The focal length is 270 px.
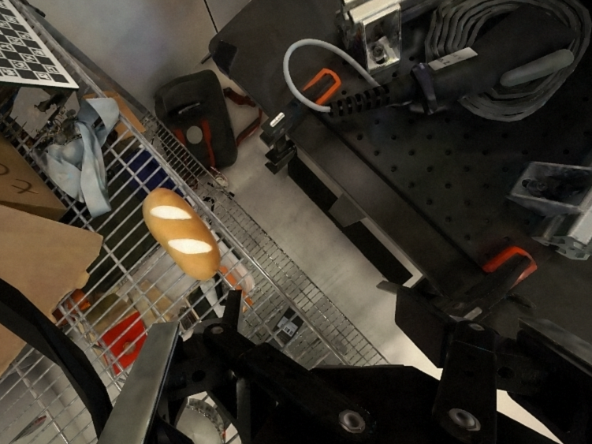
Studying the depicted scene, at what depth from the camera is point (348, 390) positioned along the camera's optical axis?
0.081m

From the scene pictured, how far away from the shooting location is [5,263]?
0.893 ft

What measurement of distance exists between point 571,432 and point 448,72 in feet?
0.930

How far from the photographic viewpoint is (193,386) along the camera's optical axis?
94 mm

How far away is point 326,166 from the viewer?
32.8 centimetres

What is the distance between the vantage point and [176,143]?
1009mm

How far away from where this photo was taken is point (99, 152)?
0.357 m

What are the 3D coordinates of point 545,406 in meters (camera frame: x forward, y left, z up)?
(0.110, -0.086, -0.065)

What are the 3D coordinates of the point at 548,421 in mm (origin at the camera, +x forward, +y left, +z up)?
(105, -83, -67)

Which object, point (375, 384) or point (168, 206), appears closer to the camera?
point (375, 384)

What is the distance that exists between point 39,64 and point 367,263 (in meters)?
1.032

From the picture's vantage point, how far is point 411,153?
32.4cm

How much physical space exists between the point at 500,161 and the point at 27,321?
0.385 meters

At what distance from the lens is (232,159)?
104.0cm

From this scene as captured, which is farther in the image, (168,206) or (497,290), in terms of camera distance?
(168,206)

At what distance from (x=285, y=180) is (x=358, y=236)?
35.2cm

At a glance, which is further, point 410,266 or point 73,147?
point 410,266

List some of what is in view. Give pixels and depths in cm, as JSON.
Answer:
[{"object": "brown bread loaf", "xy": [173, 236], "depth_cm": 30.5}, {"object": "light blue cloth strap", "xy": [59, 162], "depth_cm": 35.4}, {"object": "rucksack", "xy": [205, 120], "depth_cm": 100.7}]
